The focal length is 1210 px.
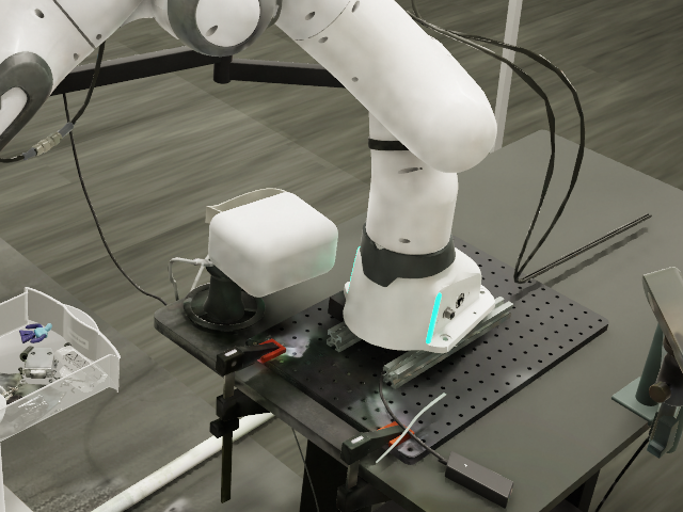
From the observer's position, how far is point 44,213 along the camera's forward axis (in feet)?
10.63

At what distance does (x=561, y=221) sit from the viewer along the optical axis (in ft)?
6.67

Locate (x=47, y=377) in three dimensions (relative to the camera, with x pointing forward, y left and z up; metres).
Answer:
(1.289, 0.316, -0.130)

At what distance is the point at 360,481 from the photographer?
1501 millimetres

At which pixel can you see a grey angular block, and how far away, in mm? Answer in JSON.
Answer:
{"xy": [40, 366], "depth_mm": 1283}

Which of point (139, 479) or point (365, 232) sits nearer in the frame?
point (365, 232)

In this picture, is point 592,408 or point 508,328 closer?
point 592,408

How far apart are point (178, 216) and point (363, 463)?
1914 mm

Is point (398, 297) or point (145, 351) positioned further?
point (145, 351)

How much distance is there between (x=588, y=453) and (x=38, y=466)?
4.296ft

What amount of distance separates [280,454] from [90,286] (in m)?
0.74

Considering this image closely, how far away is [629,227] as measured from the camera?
197.9 centimetres

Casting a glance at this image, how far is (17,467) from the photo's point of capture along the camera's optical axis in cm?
243.6

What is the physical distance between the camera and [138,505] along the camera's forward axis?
238.5cm

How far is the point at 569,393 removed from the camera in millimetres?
1643

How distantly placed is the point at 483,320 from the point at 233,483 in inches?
37.35

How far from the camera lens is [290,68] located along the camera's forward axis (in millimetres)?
1832

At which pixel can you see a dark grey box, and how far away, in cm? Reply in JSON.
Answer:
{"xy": [473, 470], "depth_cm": 146.4}

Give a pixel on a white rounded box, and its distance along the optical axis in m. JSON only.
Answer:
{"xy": [269, 241], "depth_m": 1.586}

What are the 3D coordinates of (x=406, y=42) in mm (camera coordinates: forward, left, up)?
(1360, -73, 241)
